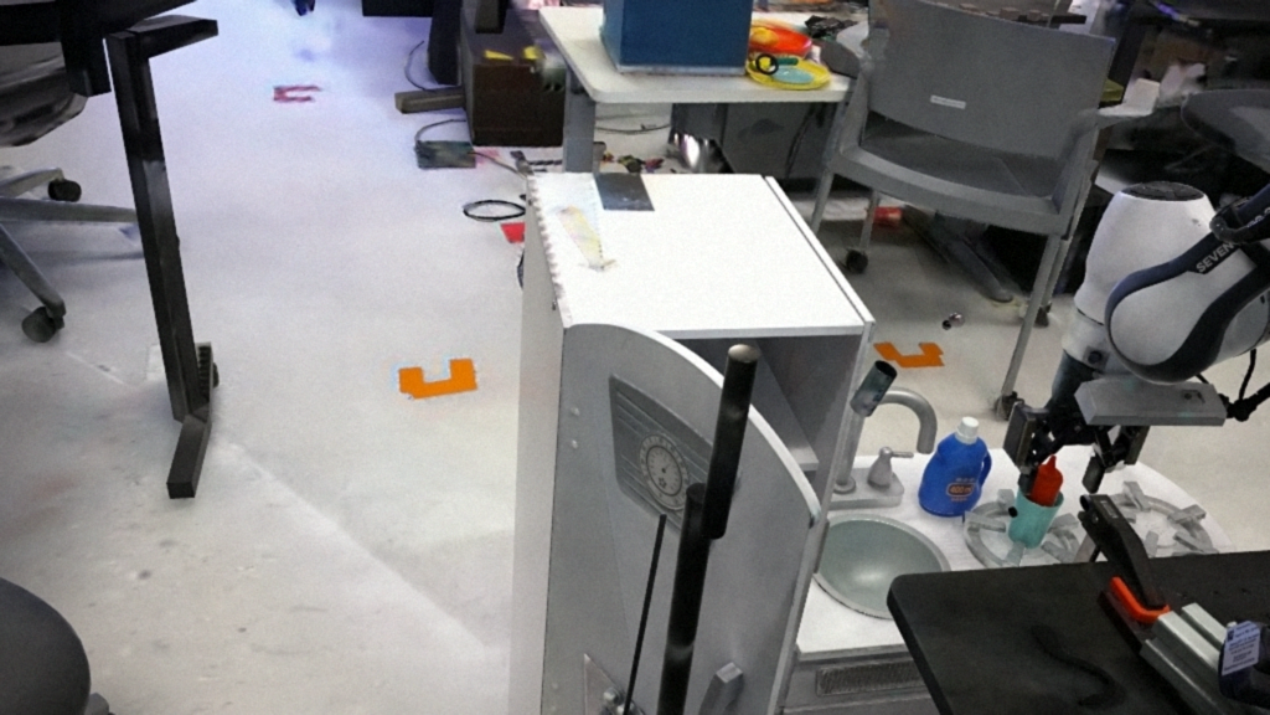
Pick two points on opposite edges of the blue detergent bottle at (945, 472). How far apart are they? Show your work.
Physical size ≈ 7.4 cm
Edge pixels: (926, 465), (982, 485)
Apparent size = √((982 − 926)² + (485 − 465)²) = 59 px
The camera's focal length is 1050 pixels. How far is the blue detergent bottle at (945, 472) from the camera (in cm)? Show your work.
Distance from the camera = focal length × physical size ÷ apparent size = 1050 × 7.4 ÷ 59 = 131.7 cm
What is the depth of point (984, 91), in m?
1.985
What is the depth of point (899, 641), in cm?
107.3
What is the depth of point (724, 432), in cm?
51.7
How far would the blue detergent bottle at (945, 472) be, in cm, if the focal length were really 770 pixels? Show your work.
Distance from the camera = focal length × physical size ÷ apparent size = 770 × 7.4 ÷ 59 = 96.6 cm
